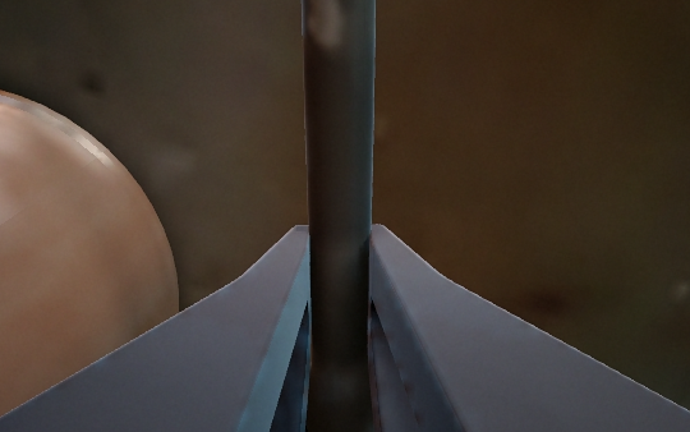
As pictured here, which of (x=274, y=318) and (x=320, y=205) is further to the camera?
(x=320, y=205)

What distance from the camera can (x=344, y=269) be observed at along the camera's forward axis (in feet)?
0.344

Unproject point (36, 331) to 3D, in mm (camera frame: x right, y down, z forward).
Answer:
(-57, 21, 114)

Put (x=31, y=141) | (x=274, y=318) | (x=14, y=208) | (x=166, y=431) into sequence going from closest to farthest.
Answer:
(x=166, y=431), (x=274, y=318), (x=14, y=208), (x=31, y=141)

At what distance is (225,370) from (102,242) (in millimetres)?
104

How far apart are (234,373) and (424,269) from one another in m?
0.038

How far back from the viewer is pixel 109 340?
0.137m

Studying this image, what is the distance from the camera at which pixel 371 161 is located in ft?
0.334

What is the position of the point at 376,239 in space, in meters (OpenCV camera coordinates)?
(0.005, 0.004, 0.101)

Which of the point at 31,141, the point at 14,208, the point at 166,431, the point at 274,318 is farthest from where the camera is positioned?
the point at 31,141

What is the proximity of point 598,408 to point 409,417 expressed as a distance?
52mm

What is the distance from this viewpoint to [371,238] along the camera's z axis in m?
0.103

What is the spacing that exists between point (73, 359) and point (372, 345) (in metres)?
0.061

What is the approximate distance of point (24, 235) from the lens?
0.124m

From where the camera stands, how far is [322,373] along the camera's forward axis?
4.47 inches

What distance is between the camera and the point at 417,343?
2.44 inches

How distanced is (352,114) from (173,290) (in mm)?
104

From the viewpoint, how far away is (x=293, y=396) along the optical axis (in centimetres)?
9.8

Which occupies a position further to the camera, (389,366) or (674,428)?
(389,366)

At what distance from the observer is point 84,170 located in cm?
15.5

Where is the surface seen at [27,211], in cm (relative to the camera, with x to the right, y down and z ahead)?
(-6.6, -0.1, 12.9)

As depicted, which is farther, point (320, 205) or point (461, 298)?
point (320, 205)
